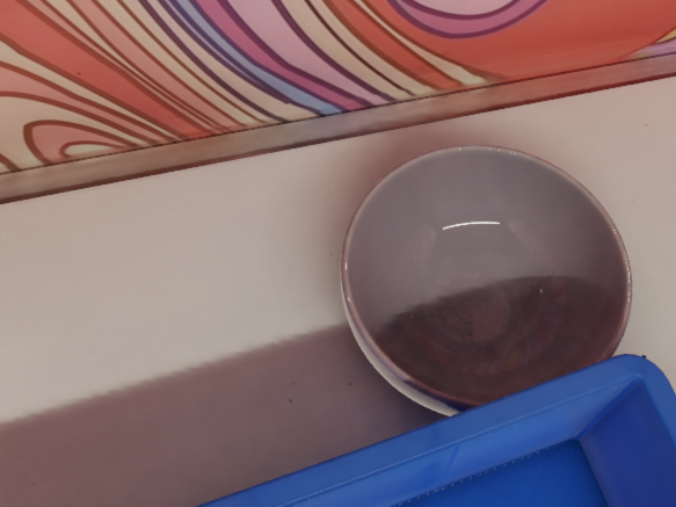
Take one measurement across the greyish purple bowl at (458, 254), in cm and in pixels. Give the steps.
Physical size ≈ 15.6 cm
Edges: (346, 317), (613, 220)
Size in pixels = sqrt((613 - 346)^2 + (317 - 220)^2) = 284 px
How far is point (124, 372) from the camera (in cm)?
37.4
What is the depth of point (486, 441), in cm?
29.5
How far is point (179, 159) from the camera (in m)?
0.461
